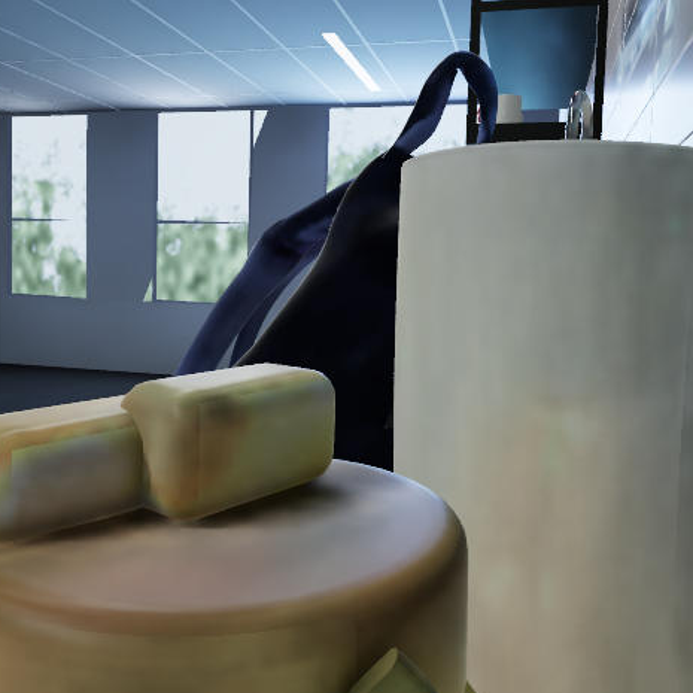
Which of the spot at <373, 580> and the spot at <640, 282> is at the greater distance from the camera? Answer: the spot at <640, 282>
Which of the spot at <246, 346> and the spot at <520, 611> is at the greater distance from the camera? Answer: the spot at <246, 346>
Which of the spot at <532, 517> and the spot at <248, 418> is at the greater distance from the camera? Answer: the spot at <532, 517>
